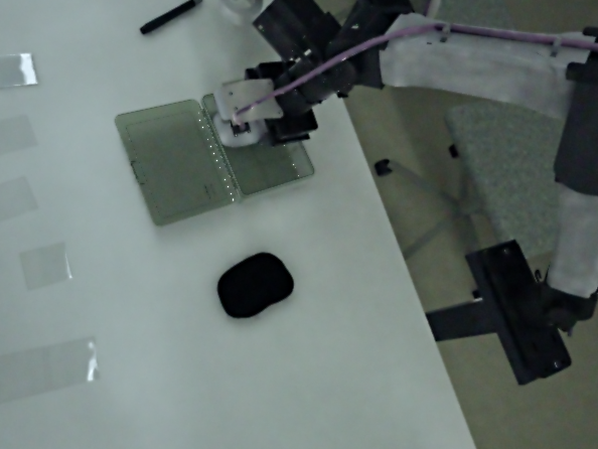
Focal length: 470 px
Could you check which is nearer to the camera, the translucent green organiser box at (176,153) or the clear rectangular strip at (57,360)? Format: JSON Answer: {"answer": "clear rectangular strip"}
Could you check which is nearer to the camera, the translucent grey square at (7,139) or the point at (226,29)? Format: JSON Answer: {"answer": "translucent grey square at (7,139)"}
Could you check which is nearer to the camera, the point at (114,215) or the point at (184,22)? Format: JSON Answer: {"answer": "point at (114,215)"}
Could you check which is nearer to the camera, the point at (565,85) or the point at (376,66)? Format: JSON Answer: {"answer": "point at (565,85)"}
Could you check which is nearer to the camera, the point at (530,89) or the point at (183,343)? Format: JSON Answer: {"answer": "point at (530,89)"}
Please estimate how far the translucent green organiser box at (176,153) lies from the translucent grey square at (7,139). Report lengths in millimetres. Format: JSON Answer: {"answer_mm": 216}
